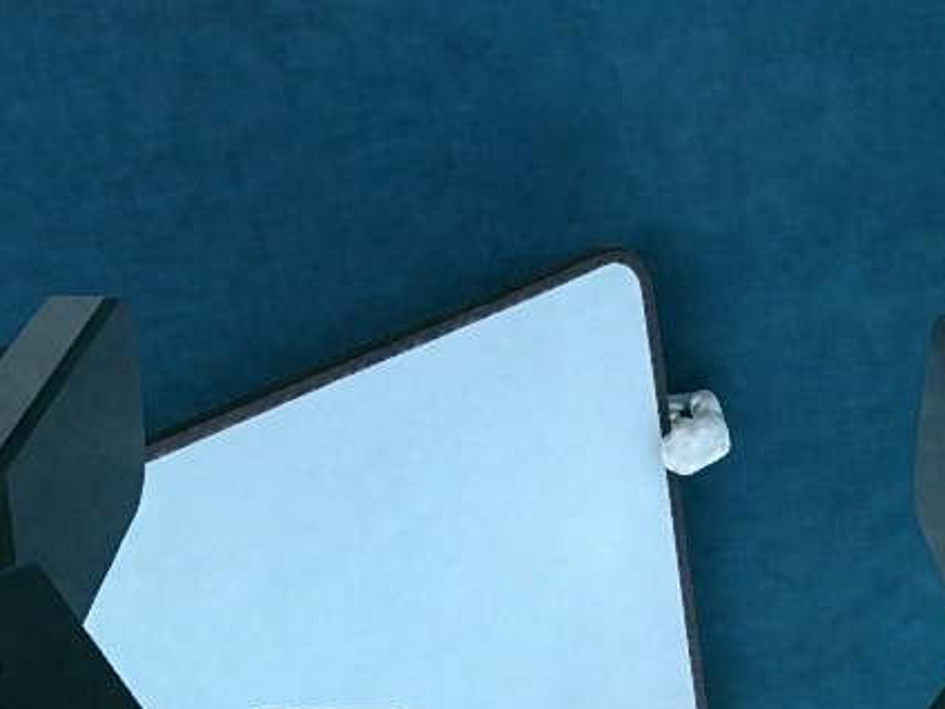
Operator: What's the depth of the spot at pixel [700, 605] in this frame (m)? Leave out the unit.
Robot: 0.492
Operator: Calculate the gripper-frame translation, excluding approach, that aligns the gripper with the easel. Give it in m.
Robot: right by 0.042 / down by 0.133
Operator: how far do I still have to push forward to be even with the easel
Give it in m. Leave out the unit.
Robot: 0.238
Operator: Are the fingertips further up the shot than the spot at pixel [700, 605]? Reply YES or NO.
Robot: YES
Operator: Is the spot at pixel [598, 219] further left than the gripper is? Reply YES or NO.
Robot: NO
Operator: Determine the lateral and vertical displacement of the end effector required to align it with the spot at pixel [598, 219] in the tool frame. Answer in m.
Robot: right by 0.017 / down by 0.081
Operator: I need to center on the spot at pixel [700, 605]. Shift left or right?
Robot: right
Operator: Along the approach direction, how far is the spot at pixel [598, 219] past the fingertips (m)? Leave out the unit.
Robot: 0.281
